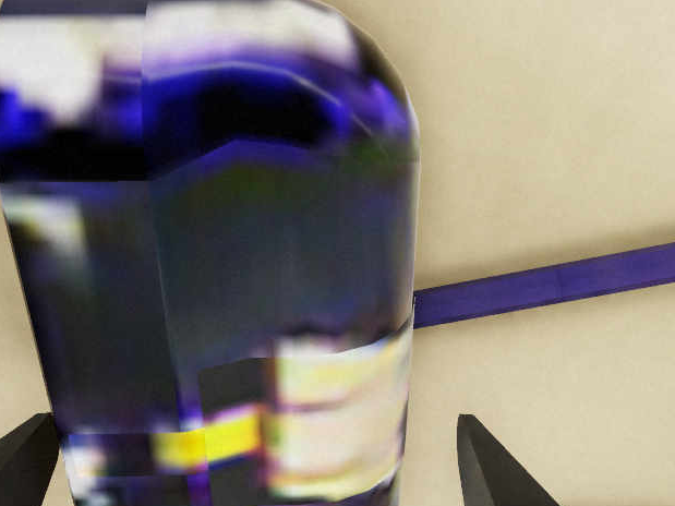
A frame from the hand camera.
Q: Say the depth of pixel 49,136. No need to be exact. Spell it out.
A: Eight centimetres.
Q: Which of pixel 461,195 and pixel 143,28 is at the front, depth-wise?
A: Pixel 143,28.
Q: how far pixel 143,28 from pixel 507,27
No need to be exact. Spell it out.
A: Four centimetres.
Q: depth of pixel 5,260
No need to be exact. Spell it out.
A: Twelve centimetres.
